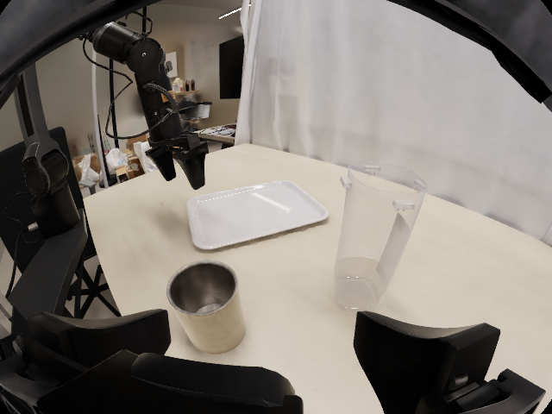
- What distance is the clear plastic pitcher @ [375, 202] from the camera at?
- 176 millimetres
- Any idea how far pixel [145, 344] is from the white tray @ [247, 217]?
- 369 millimetres
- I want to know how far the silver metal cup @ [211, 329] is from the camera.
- 183 millimetres
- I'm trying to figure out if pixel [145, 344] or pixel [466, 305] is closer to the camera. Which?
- pixel [145, 344]
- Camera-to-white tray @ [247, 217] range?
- 446 millimetres
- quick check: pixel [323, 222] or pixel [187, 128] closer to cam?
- pixel [187, 128]
